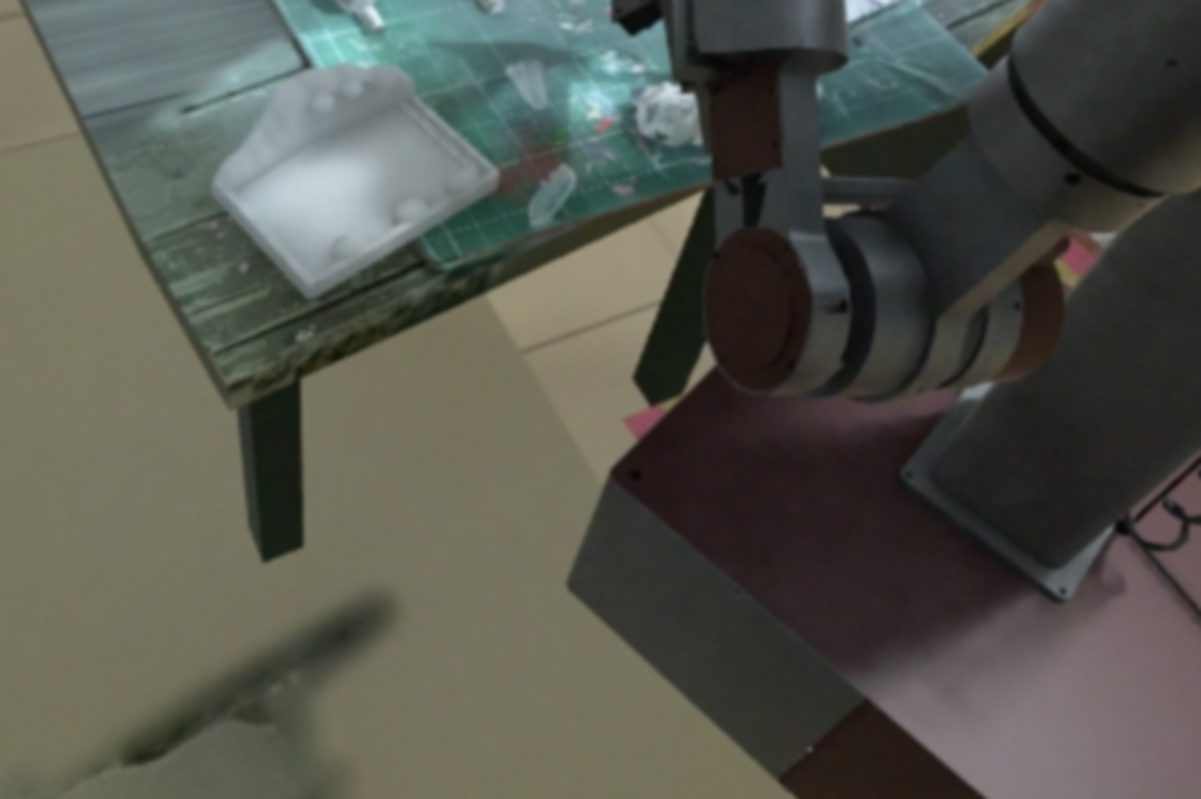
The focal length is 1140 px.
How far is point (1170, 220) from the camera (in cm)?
79.1
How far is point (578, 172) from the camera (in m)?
0.715
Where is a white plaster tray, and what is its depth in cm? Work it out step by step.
Location: (314, 217)
Edges: (274, 94), (409, 242)
Size in pixels = sqrt((409 - 274)**2 + (242 - 94)**2) = 200 px
True size ~ 11.9 cm
Distance from the camera = focal length * true size / size in pixels = 1140 * 11.9 / 200 = 67.8 cm
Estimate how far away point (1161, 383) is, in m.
0.863
